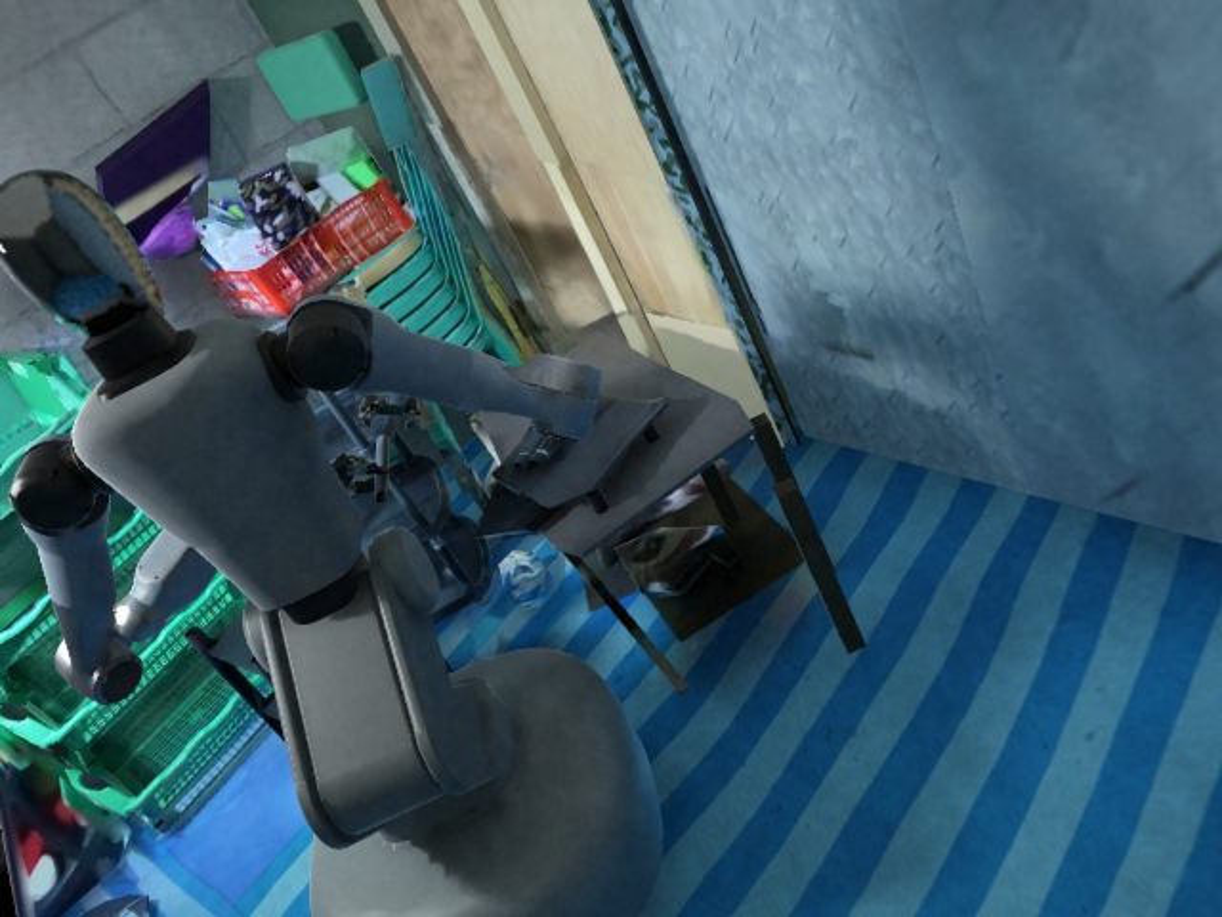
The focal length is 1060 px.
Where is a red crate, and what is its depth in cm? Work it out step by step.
Pixel: (296, 276)
Edges: (229, 308), (402, 195)
Span in the image = √((402 - 229)² + (308 - 195)²) = 207 px
Physical span ≈ 49.4 cm
Distance = focal length × physical span / span in the image = 1060 × 49.4 / 207 = 253.0 cm
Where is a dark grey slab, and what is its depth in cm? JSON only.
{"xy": [590, 472], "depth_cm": 186.9}
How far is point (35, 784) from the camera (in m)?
2.220
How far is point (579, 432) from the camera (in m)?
1.531
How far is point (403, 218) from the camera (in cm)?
252.3
